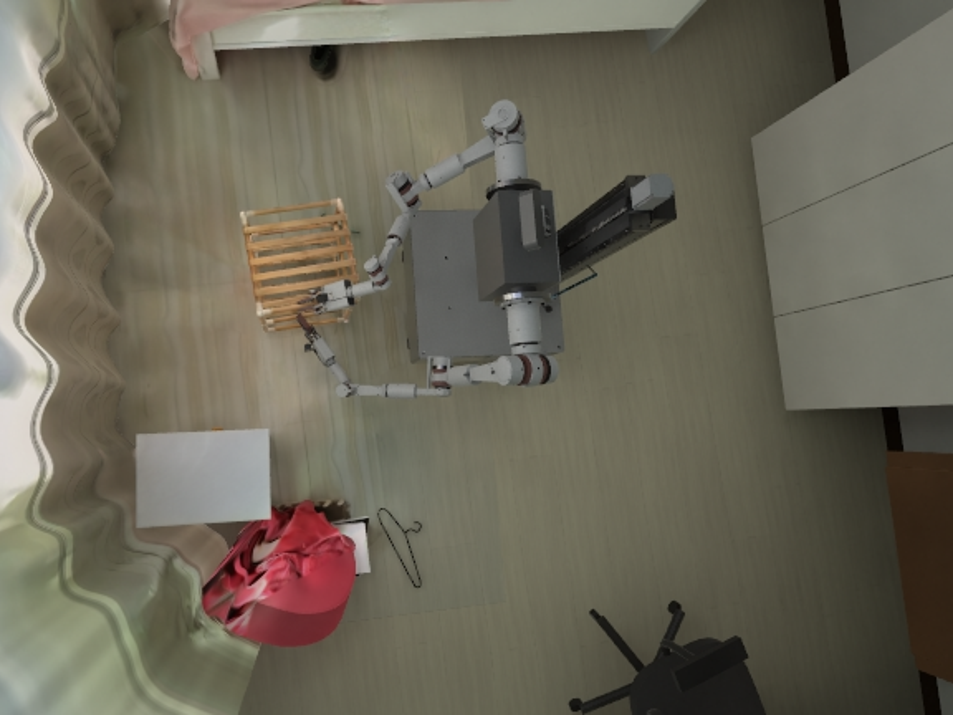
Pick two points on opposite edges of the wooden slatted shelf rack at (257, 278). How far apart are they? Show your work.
Real span: about 33.6 cm
Edges: (251, 273), (353, 254)
Span in pixels = sqrt((353 - 251)^2 + (273 - 254)^2) = 104 px
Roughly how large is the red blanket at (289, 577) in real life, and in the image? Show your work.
Real span: about 49.5 cm
Edges: (248, 638), (327, 521)
Span in pixels = sqrt((327 - 248)^2 + (638 - 521)^2) = 141 px
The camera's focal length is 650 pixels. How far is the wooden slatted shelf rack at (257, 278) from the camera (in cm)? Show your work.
Distance = focal length * real span / span in pixels = 650 * 33.6 / 104 = 210.0 cm
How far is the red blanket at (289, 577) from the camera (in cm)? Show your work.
Distance = focal length * real span / span in pixels = 650 * 49.5 / 141 = 228.2 cm
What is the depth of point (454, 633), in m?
2.65
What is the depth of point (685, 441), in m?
2.91
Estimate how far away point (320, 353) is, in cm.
230.0
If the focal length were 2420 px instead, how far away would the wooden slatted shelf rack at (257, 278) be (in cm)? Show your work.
Distance = focal length * real span / span in pixels = 2420 * 33.6 / 104 = 781.8 cm
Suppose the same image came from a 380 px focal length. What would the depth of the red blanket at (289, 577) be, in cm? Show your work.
Distance = focal length * real span / span in pixels = 380 * 49.5 / 141 = 133.4 cm
